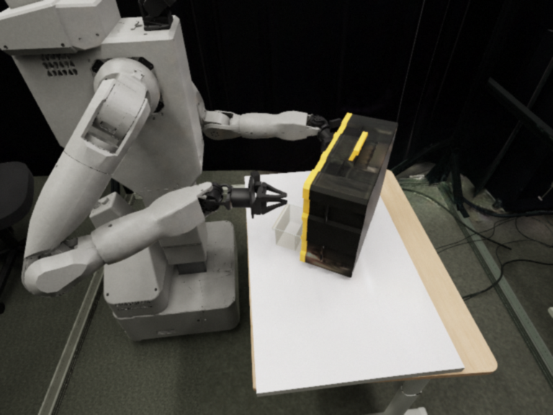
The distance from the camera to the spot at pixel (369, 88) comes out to 200 centimeters.
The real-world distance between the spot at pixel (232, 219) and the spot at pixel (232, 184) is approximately 33 centimeters.
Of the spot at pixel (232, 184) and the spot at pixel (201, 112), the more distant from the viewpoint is the spot at pixel (232, 184).
